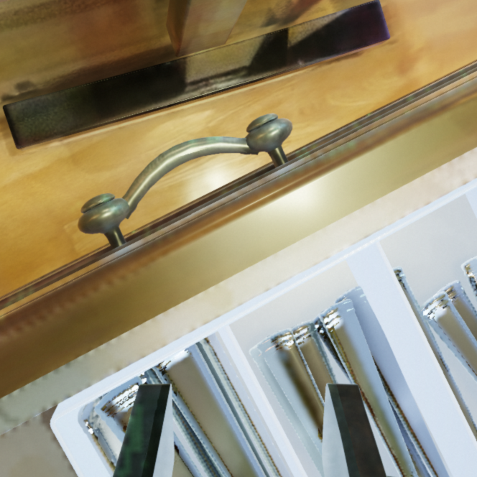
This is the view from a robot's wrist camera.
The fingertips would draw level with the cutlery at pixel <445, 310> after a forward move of 5.5 inches.
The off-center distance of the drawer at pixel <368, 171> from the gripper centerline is 1.4 inches to the right.
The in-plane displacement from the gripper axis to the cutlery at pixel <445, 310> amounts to 3.9 inches to the right and 1.9 inches down.
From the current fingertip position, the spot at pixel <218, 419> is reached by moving 0.4 inches to the left, 2.9 inches down and 3.6 inches forward.
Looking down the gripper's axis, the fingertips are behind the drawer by 2.1 inches.
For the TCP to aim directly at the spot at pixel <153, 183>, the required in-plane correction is 1.4 inches to the left and 0.9 inches up.
